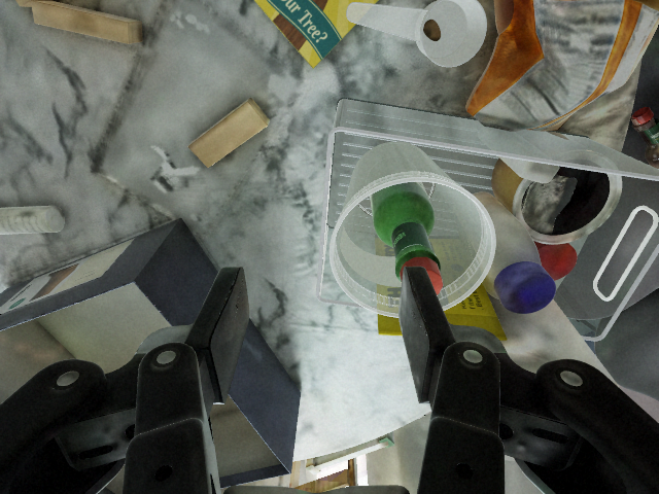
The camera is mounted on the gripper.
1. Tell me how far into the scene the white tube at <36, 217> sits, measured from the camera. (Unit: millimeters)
~400 millimeters.
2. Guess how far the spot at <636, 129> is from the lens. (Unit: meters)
~0.62 meters.
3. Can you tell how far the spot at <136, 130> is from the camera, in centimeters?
~38 centimeters.
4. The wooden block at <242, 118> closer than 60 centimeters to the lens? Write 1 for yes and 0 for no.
1
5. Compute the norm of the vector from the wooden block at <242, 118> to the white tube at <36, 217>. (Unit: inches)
~10 inches.
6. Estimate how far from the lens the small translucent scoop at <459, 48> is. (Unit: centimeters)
~32 centimeters.
